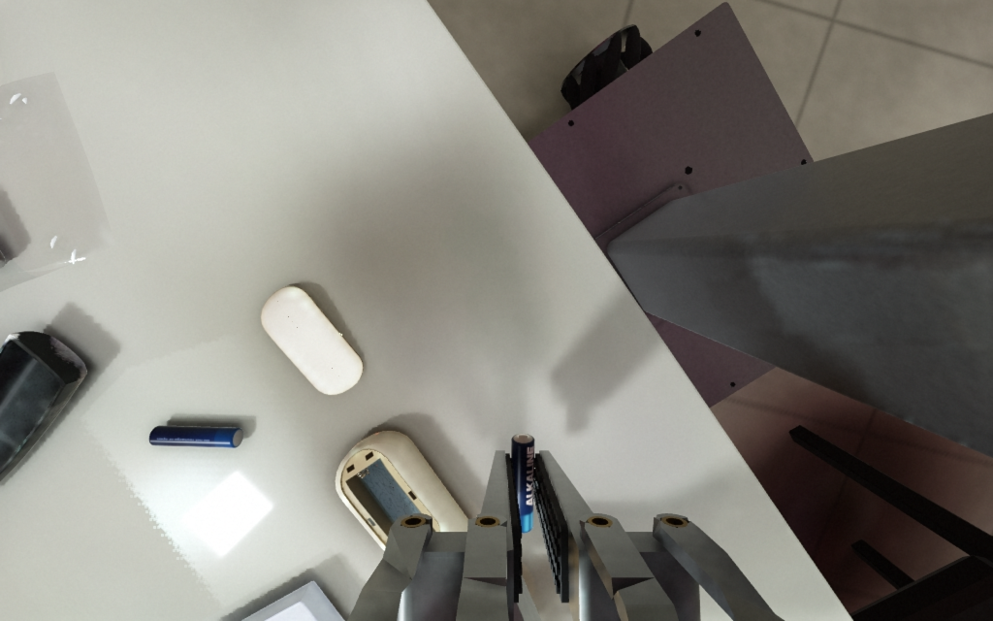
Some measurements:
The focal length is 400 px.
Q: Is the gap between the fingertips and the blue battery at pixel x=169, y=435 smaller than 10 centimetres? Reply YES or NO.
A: NO
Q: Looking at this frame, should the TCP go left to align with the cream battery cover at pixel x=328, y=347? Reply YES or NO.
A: YES
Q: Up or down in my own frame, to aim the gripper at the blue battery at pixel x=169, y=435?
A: up
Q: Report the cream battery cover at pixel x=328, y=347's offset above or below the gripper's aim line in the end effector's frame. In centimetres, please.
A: 5.7 up
